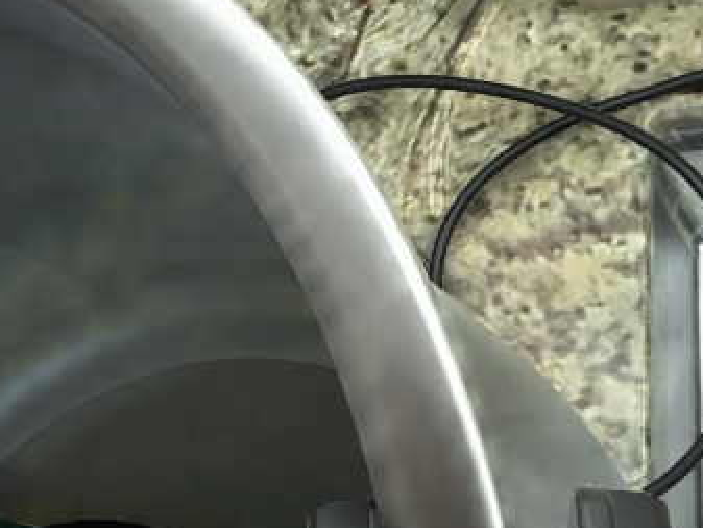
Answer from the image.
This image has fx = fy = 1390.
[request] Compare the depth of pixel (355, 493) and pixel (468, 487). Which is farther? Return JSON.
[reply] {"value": "pixel (355, 493)"}
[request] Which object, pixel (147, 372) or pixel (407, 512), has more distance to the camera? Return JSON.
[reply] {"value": "pixel (147, 372)"}
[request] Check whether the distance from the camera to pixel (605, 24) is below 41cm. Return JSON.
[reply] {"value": false}
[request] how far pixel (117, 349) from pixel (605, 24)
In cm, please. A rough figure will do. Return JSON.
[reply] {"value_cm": 47}
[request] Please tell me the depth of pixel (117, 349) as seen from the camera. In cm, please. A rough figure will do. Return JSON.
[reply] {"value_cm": 27}
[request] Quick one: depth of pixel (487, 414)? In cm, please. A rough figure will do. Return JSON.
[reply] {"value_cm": 14}
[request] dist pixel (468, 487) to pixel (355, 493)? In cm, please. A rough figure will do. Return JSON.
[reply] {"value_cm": 15}
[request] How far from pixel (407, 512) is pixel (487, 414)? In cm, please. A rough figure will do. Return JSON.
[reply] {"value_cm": 5}
